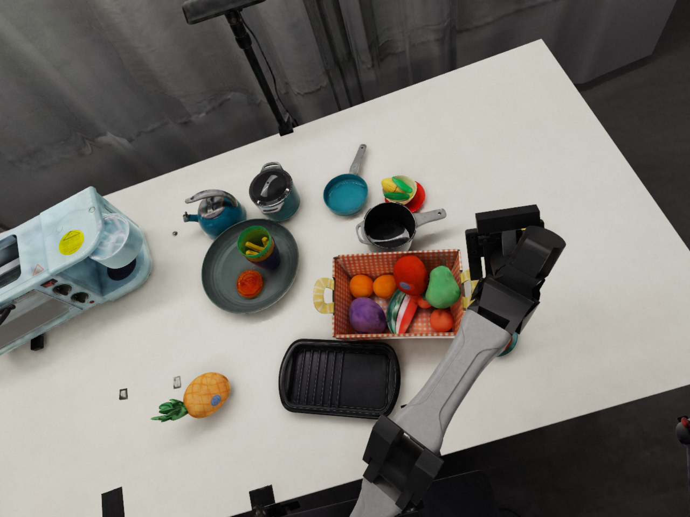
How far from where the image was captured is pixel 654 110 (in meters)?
1.900

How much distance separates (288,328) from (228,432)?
0.832 feet

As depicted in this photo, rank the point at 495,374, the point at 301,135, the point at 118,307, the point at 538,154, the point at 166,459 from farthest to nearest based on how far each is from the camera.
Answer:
the point at 301,135 → the point at 118,307 → the point at 538,154 → the point at 166,459 → the point at 495,374

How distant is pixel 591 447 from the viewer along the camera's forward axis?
145.2 centimetres

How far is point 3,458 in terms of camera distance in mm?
1038

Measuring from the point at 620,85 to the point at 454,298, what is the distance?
1.737 meters

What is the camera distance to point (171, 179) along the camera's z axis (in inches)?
50.65

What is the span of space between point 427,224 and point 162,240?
2.312 ft

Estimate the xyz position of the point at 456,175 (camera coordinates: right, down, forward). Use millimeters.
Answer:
(274, -205, 1093)

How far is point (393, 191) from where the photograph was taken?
1.051 m

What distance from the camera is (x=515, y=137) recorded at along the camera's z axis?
1.101 metres

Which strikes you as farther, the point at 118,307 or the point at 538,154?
the point at 118,307

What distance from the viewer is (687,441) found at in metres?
0.509

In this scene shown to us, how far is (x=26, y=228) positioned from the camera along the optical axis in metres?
1.043

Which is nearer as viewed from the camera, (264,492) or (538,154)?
(264,492)

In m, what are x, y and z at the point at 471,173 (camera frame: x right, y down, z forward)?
(0.310, -0.207, 1.085)

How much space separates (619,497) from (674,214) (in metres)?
1.051
